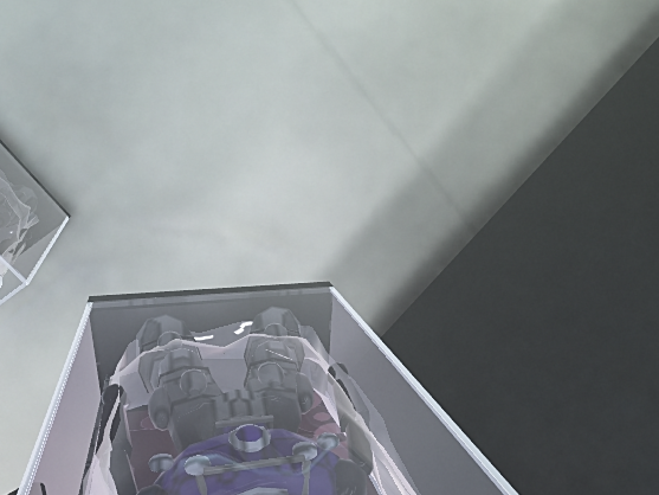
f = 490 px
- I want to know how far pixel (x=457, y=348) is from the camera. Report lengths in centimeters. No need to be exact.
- 29 cm
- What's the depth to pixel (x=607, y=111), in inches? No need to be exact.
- 13 in
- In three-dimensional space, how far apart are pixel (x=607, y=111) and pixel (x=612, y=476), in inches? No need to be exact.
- 9 in
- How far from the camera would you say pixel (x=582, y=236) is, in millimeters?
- 280 mm
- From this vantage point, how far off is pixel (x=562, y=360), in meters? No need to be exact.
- 0.24 m
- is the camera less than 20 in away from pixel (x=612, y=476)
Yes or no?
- yes
